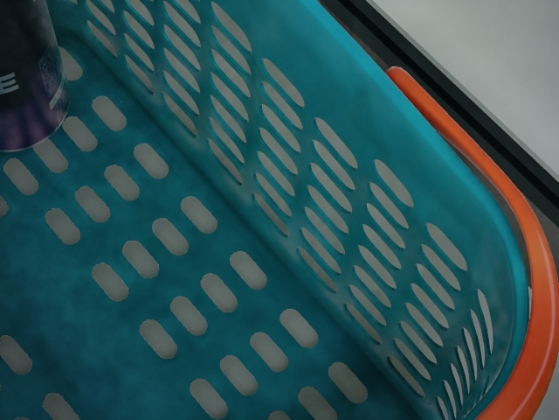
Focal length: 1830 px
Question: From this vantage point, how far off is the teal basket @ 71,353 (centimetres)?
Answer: 84.0 cm

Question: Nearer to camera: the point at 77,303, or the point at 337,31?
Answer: The point at 337,31

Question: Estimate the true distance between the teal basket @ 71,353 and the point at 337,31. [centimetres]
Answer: 24.6 cm

